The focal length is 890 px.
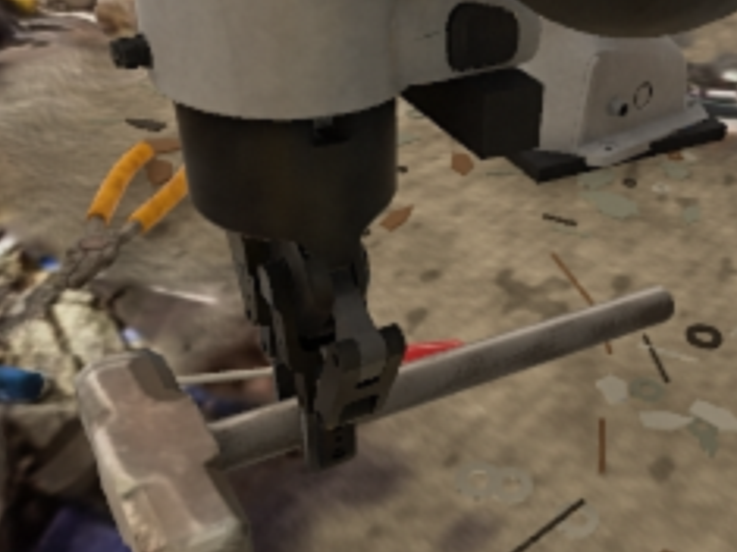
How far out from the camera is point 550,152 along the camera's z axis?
0.71m

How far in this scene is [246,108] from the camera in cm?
28.3

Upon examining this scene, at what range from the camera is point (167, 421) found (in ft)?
1.24

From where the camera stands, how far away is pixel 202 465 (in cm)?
36.1

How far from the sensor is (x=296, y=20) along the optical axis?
0.27 metres

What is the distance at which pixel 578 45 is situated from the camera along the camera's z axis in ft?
2.19

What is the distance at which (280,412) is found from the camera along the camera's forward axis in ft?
1.30

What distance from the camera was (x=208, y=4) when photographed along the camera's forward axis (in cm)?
26.8

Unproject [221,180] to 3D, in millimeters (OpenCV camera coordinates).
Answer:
(-44, -31, 310)

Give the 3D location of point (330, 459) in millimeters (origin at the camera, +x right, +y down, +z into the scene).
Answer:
(-11, 79, 389)

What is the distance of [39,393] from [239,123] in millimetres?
264

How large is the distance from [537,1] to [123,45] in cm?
14.1

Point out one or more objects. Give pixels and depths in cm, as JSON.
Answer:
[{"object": "orange handled pliers", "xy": [76, 261], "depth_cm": 58.3}, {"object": "sledgehammer", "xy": [177, 541], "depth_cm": 33.2}]
